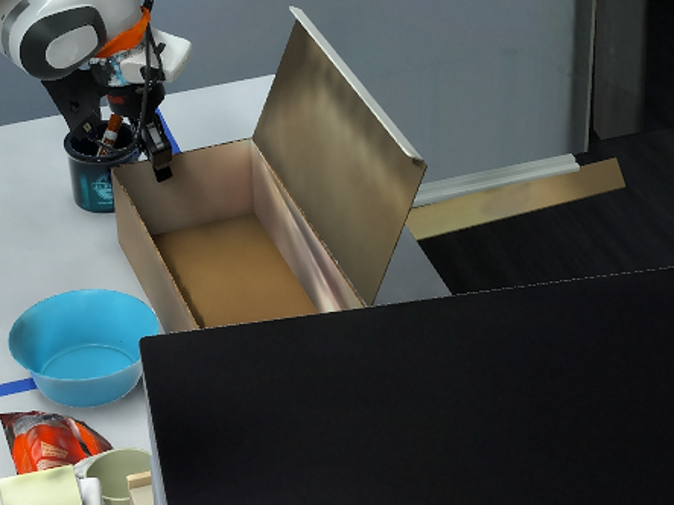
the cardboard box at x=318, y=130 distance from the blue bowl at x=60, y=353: 0.42 metres.
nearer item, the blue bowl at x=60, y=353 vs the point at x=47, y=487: The point at x=47, y=487.
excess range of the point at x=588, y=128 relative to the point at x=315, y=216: 1.76 metres.
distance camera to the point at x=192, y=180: 2.58 metres.
